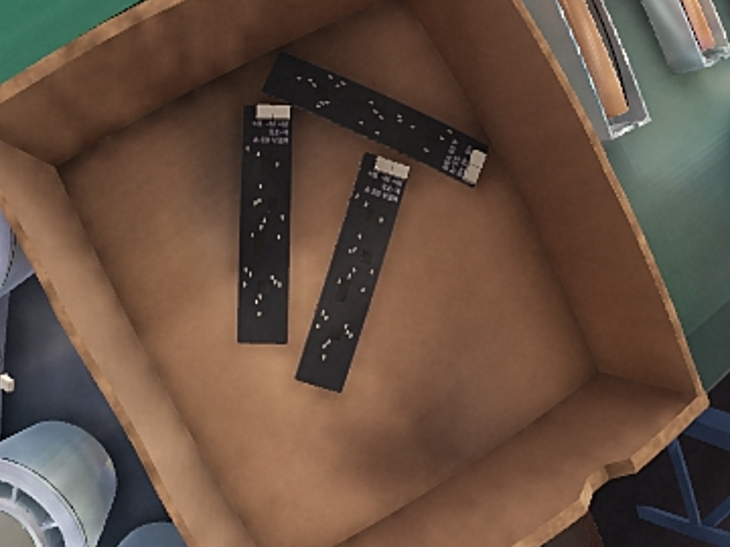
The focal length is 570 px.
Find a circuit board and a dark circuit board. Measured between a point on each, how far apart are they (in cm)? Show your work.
Circuit board: pixel (272, 201), depth ≈ 21.9 cm
Dark circuit board: pixel (353, 304), depth ≈ 22.1 cm
Gap across the image ≈ 5.1 cm
Depth gap = 22.1 - 21.9 = 0.2 cm
Total distance = √(gap across the image² + depth gap²) = √(5.1² + 0.2²) = 5.1 cm
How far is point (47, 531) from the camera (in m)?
0.169
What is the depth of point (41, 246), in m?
0.157
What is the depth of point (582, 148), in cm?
16.0
